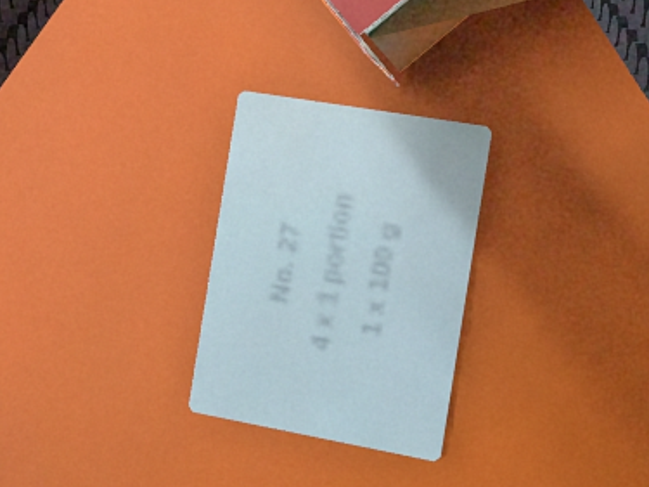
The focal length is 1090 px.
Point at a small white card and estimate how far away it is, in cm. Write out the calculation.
Location: (303, 312)
Endpoints: (313, 436), (366, 109)
Apparent size = sqrt((366 - 313)^2 + (436 - 109)^2) = 331 px
Physical size ≈ 6.2 cm
Depth = focal length * physical size / apparent size = 1090 * 6.2 / 331 = 20.4 cm
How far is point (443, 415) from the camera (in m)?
0.20
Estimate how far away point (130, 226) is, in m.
0.21
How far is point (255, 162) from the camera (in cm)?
20.6
